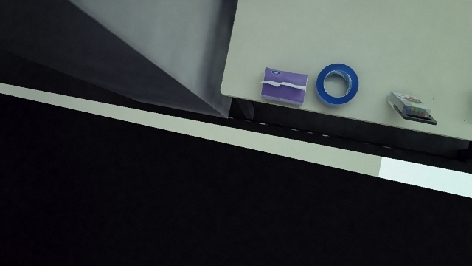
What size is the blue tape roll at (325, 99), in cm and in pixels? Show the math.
Physical span ≈ 12.5 cm
Edges: (320, 100), (352, 69)
Span in pixels = sqrt((352 - 320)^2 + (100 - 69)^2) = 45 px
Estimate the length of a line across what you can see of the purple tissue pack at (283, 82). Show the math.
Physical span ≈ 9.2 cm
Edges: (280, 101), (285, 71)
Span in pixels = sqrt((285 - 280)^2 + (101 - 71)^2) = 30 px
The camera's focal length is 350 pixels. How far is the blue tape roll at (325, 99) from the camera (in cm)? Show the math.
Depth = focal length * physical span / span in pixels = 350 * 12.5 / 45 = 97.2 cm
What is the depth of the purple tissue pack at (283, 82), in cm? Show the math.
Depth = focal length * physical span / span in pixels = 350 * 9.2 / 30 = 107.3 cm
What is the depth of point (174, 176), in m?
1.863
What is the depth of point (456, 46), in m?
1.023
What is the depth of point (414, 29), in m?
1.036
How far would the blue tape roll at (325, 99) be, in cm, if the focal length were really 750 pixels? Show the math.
Depth = focal length * physical span / span in pixels = 750 * 12.5 / 45 = 208.3 cm
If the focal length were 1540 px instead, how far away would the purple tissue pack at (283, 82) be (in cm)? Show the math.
Depth = focal length * physical span / span in pixels = 1540 * 9.2 / 30 = 472.3 cm
